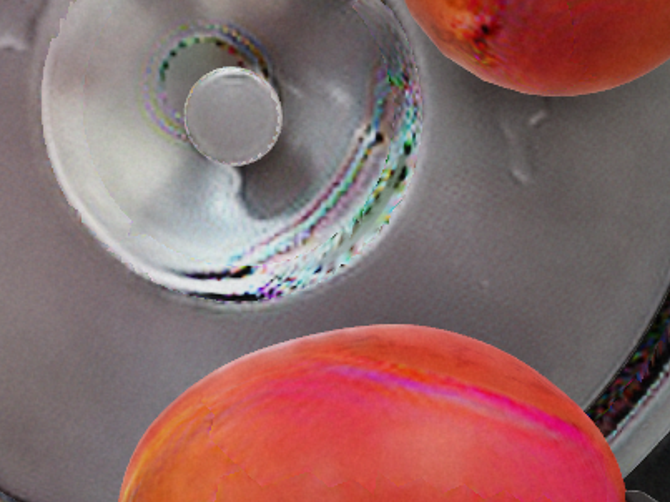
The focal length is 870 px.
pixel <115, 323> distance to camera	7.0 inches.
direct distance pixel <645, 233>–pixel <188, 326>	3.7 inches.
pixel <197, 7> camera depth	7.1 inches.
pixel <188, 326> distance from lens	7.0 inches.
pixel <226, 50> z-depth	7.3 inches.
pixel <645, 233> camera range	6.8 inches.
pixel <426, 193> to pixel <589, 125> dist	1.4 inches.
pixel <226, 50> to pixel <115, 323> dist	2.4 inches.
